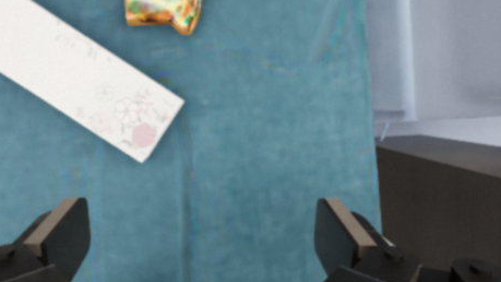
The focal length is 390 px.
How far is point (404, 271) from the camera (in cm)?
9.3
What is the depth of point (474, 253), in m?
0.398
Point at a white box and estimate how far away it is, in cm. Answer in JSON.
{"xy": [98, 82], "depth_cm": 30.0}
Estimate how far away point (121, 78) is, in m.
0.299
